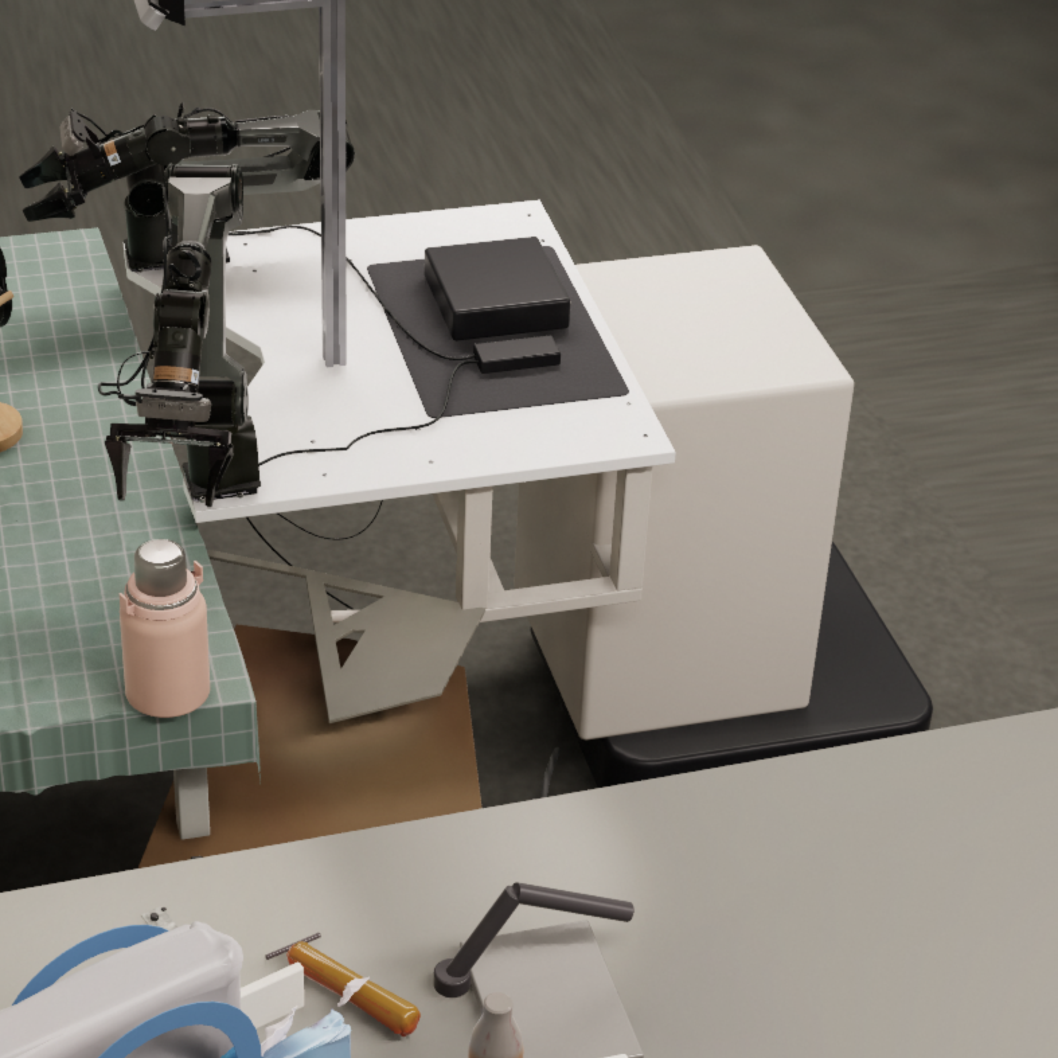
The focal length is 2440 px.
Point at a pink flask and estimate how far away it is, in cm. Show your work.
Pixel: (160, 647)
Edges: (122, 643), (208, 637)
Apparent size = √((208 − 122)² + (643 − 637)²) = 86 px
Real size ≈ 10.4 cm
Depth = focal length × real size ÷ apparent size = 2440 × 10.4 ÷ 86 = 295.1 cm
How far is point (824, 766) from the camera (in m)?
2.899
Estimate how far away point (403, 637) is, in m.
3.468
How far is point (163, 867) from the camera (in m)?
2.742
